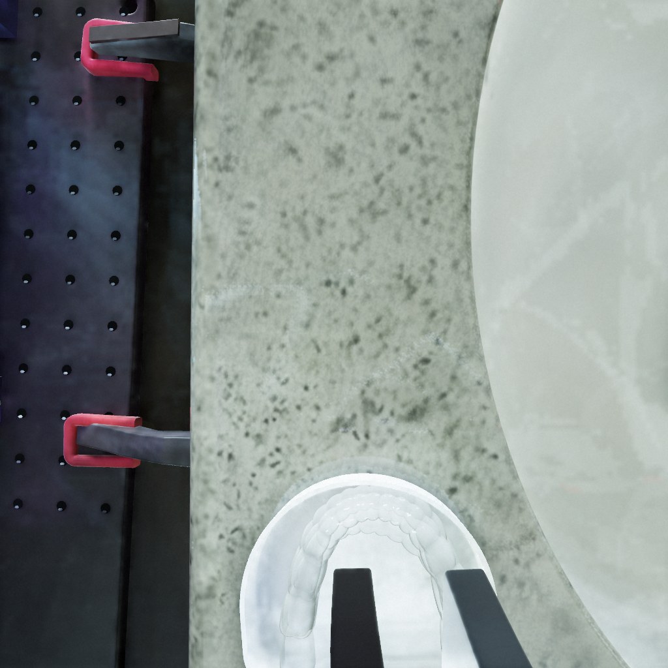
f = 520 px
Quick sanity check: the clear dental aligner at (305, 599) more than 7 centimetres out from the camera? yep
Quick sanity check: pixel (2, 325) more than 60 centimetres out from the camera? nope
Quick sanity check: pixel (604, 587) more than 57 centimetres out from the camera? nope
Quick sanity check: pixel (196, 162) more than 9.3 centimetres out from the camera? yep
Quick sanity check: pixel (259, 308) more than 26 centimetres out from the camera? nope
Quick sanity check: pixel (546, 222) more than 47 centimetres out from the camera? nope
